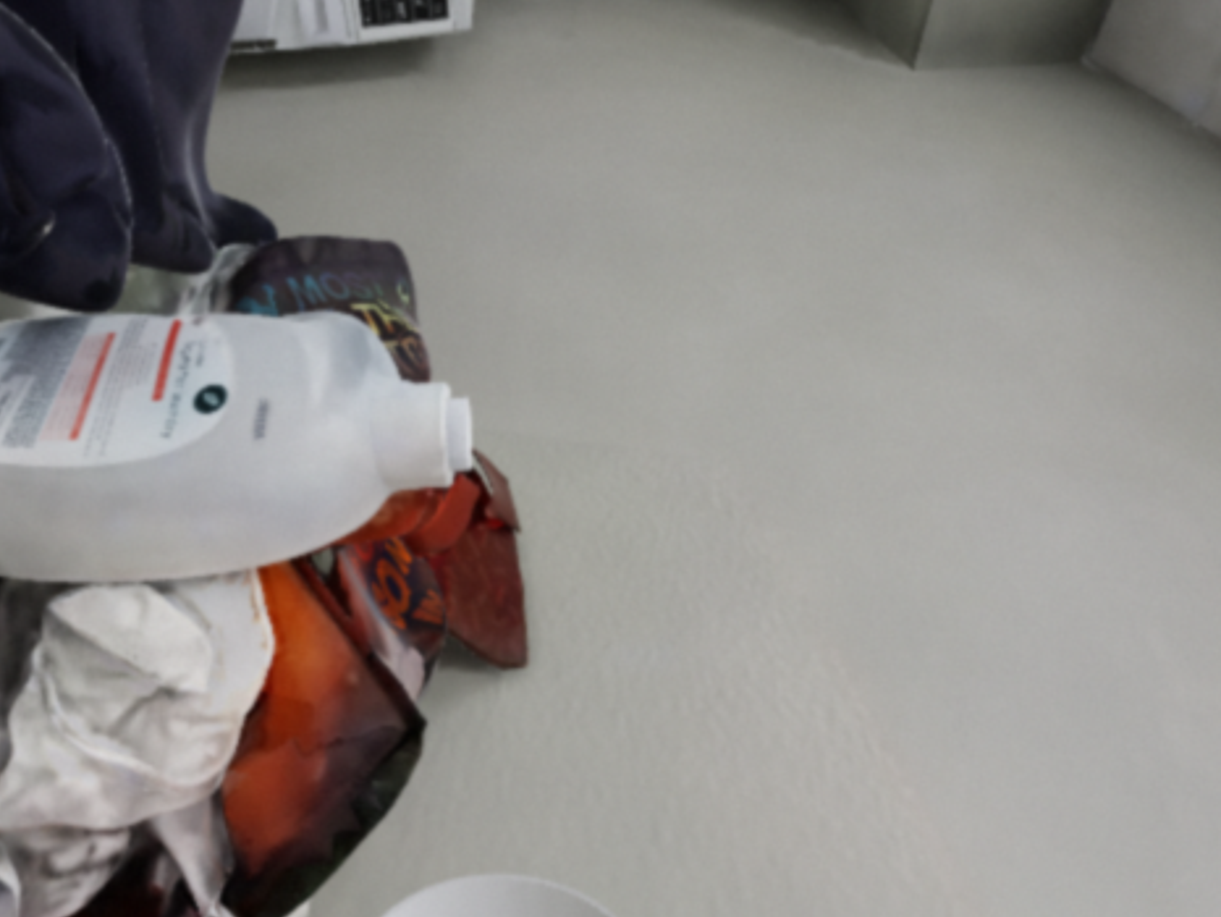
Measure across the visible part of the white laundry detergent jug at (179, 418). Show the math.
True size: about 13.9 cm
Edges: (178, 317), (181, 578)
Size in pixels = sqrt((181 - 178)^2 + (578 - 317)^2) = 261 px
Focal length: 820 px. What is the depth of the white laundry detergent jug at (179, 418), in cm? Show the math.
Distance = focal length * true size / size in pixels = 820 * 13.9 / 261 = 43.7 cm
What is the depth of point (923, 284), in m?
1.191
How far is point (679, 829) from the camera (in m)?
0.639
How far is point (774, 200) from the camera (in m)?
1.405
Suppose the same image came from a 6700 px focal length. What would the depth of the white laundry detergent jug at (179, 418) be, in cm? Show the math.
Distance = focal length * true size / size in pixels = 6700 * 13.9 / 261 = 356.8 cm
